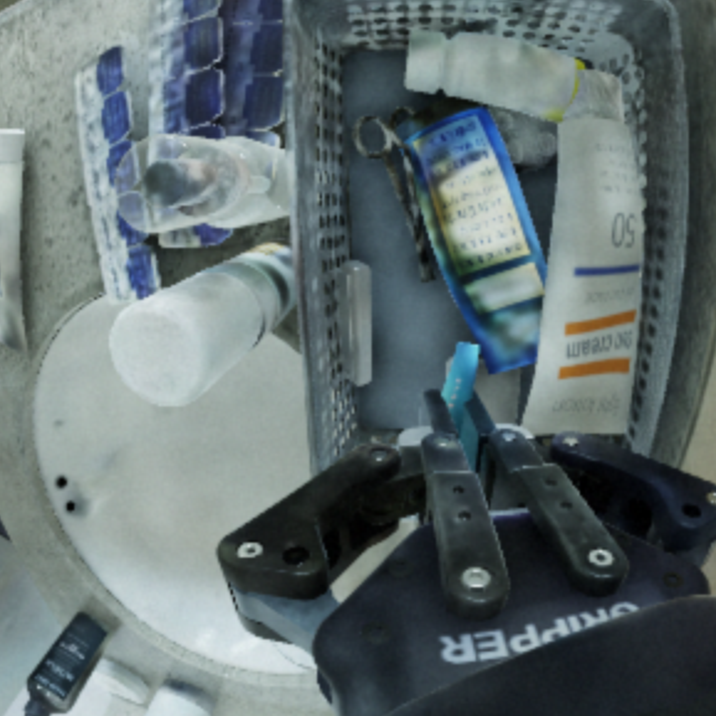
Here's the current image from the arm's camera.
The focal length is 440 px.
In terms of distance to the camera, between point (162, 350) and point (650, 372) the larger belongs to point (650, 372).
In terms of distance to the camera, between point (365, 50) and point (635, 11) the larger belongs to point (365, 50).
Judging by eye, point (687, 429) is 148 mm from the camera.
Measured from the camera, the white tube located at (605, 310) is 162 mm away.
The camera sees the small teal tube located at (457, 385) at a depth of 155 mm.
Judging by eye, point (553, 97) is 145 mm from the camera.
The depth at point (308, 328) is 169 mm.
